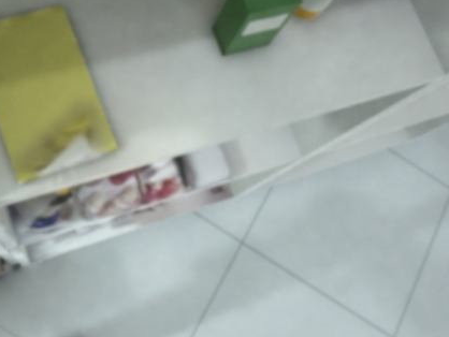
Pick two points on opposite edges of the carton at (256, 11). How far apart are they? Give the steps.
True span: about 10.5 cm
Endpoints: (215, 22), (302, 0)
Span in pixels = sqrt((302 - 215)^2 + (22 - 0)^2) = 90 px
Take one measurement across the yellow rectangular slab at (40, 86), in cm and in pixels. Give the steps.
True span: about 18.2 cm
Endpoints: (16, 16), (68, 167)
Span in pixels = sqrt((68 - 16)^2 + (167 - 16)^2) = 160 px
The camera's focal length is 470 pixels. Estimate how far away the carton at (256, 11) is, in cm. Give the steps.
Depth = focal length * true span / span in pixels = 470 * 10.5 / 90 = 54.8 cm
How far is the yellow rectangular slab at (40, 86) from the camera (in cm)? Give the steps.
Depth = focal length * true span / span in pixels = 470 * 18.2 / 160 = 53.5 cm
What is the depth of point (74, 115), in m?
0.511
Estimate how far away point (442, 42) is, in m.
0.619
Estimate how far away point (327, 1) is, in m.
0.568
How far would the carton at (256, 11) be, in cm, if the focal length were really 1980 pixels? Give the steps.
Depth = focal length * true span / span in pixels = 1980 * 10.5 / 90 = 231.0 cm
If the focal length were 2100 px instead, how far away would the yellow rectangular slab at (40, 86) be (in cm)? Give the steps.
Depth = focal length * true span / span in pixels = 2100 * 18.2 / 160 = 238.9 cm
